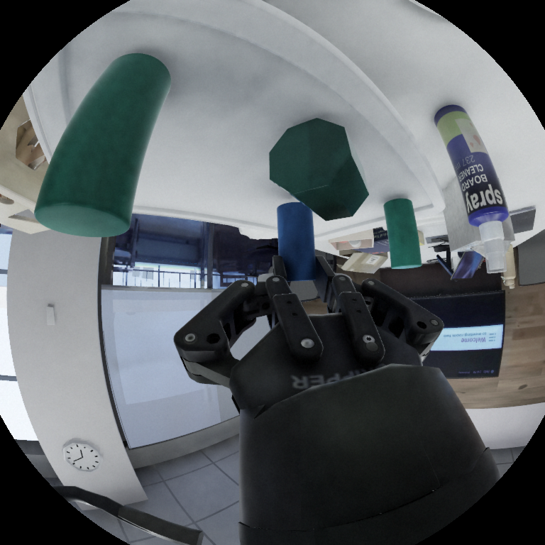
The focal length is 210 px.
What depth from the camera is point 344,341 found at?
8.2 cm

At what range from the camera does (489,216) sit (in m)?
0.12

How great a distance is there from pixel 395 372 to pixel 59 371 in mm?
1660

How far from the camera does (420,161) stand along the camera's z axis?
98 mm

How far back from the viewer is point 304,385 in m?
0.06

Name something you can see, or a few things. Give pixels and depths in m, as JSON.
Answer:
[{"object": "green cylinder", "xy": [120, 140], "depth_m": 0.035}, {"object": "blue spray bottle", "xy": [492, 204], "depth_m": 0.110}, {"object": "clear cap", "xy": [494, 260], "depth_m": 0.120}, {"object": "green toy block", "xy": [311, 148], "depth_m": 0.078}, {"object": "blue cylinder", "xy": [301, 240], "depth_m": 0.155}]

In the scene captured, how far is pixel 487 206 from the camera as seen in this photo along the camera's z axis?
11.6 centimetres

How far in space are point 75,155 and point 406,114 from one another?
0.29 m

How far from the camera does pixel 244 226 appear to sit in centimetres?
24.1

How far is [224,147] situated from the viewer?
10.6cm

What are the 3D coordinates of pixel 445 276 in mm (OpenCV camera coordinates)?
(1465, 33, 1378)

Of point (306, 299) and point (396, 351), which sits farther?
point (306, 299)

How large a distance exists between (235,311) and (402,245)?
0.14 m

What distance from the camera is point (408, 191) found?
148 millimetres

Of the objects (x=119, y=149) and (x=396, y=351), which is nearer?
(x=119, y=149)

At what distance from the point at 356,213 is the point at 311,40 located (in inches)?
7.46

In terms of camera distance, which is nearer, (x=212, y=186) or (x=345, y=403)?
(x=345, y=403)

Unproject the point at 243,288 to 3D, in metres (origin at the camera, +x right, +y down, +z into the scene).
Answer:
(-0.016, 0.009, 0.115)
